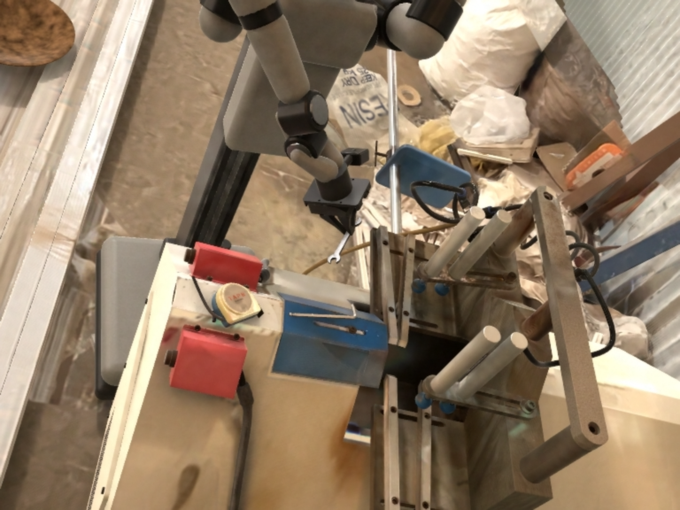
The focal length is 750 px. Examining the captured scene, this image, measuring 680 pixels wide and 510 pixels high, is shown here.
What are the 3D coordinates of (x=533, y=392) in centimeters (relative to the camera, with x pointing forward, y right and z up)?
(118.1, 30.6, -21.8)

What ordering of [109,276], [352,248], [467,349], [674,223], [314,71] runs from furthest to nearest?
[674,223] > [109,276] > [352,248] > [314,71] > [467,349]

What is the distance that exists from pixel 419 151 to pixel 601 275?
4.195 feet

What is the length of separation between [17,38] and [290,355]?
2.099m

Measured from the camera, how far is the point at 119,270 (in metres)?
2.141

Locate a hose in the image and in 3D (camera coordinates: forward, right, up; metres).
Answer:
[614,334], at (1.150, 0.423, -0.122)

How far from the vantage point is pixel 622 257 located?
2.532m

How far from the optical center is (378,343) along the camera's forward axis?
121.9 centimetres

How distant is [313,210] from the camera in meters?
1.257

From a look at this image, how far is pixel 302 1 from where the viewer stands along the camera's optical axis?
127.0 centimetres

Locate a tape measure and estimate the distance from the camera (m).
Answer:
[243,304], 1.123 m

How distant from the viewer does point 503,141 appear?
314.2 cm

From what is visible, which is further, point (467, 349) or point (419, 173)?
point (419, 173)

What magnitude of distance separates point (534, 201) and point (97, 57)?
2.052m

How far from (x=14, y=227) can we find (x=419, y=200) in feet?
4.901

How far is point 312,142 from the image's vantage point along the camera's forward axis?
1164 mm

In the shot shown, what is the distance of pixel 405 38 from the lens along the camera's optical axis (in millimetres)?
1307

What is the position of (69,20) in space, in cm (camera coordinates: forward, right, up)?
(275.7, -100.0, 86.6)

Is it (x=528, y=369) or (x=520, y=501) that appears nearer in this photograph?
(x=520, y=501)

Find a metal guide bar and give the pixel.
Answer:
[385, 299]
